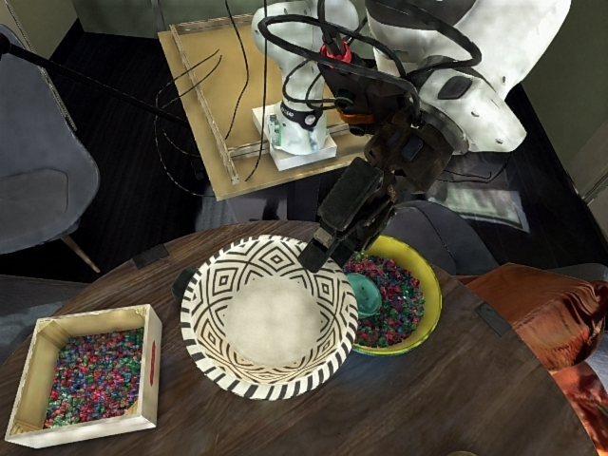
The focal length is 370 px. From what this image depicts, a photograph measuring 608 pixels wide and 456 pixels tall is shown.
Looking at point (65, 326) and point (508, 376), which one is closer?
point (65, 326)

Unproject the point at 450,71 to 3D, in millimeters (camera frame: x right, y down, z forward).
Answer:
(122, -130, 307)

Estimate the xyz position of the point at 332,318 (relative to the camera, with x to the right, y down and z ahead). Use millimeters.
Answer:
(26, 83, 338)

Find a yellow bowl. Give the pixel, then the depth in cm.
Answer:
(431, 311), 47.8 cm

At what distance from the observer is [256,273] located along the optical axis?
36.9cm

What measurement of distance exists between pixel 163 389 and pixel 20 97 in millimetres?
1610

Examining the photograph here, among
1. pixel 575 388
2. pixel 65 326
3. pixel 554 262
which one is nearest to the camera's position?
pixel 65 326

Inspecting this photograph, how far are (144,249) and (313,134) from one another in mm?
1139

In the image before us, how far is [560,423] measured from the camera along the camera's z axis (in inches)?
18.24

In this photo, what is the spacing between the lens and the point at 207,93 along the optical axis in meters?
1.336

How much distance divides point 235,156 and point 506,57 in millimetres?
892

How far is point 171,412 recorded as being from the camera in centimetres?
44.8

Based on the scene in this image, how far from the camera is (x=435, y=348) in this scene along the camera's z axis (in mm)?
514

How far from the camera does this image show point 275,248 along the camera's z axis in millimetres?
361

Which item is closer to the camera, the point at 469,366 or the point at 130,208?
the point at 469,366

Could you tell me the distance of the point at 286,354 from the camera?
32.7cm

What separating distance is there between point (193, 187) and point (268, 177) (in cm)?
106.8

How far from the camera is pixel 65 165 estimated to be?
63.16 inches

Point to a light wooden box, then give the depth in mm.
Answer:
[34, 380], 422 mm

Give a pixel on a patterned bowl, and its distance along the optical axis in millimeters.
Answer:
(284, 310), 352 millimeters
